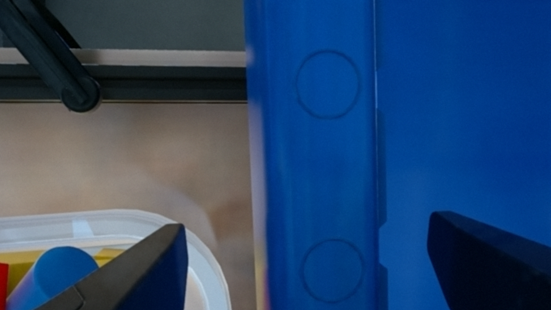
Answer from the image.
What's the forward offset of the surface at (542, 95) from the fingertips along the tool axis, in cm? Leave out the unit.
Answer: 19.4
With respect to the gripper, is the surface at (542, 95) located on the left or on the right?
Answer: right
